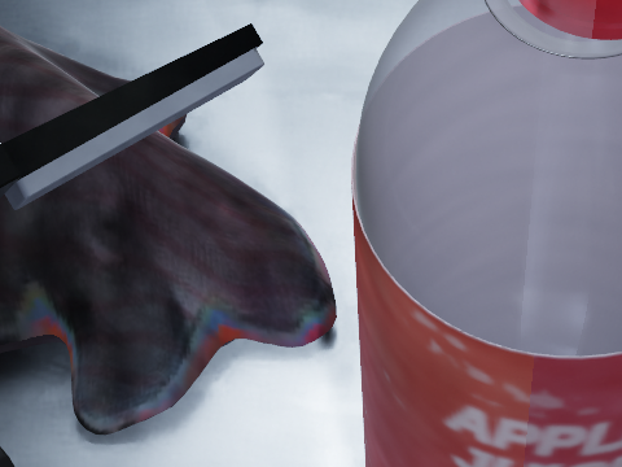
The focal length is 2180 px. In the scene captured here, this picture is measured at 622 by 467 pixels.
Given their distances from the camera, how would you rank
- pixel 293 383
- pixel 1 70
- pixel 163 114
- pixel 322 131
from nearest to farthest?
pixel 163 114 < pixel 1 70 < pixel 293 383 < pixel 322 131

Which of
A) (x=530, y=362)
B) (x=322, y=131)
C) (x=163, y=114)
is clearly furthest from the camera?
(x=322, y=131)

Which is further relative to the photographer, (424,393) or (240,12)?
(240,12)

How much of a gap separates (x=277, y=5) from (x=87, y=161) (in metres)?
0.356

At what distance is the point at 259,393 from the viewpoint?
60.6cm

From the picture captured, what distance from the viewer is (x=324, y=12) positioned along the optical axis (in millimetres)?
674

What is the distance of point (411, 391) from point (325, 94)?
243mm

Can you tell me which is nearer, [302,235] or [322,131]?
[302,235]

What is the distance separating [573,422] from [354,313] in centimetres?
21.4

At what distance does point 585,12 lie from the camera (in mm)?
337

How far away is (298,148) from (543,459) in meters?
0.241

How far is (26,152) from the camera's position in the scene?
32.3 cm

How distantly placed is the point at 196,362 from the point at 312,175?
77mm

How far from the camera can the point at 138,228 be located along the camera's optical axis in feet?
1.900

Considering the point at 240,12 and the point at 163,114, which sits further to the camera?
the point at 240,12

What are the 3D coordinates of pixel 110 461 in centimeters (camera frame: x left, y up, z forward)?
(5.5, -6.2, 59.7)

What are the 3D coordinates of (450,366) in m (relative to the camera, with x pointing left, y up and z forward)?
(-0.026, -0.025, 0.404)

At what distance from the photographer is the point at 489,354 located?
391 mm

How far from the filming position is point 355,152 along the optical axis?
1.361ft

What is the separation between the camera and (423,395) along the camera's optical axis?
1.386 feet

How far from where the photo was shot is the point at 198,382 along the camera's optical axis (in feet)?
1.997

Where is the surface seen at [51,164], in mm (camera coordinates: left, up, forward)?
(39, 10, 324)

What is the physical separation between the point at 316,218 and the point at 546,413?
237mm
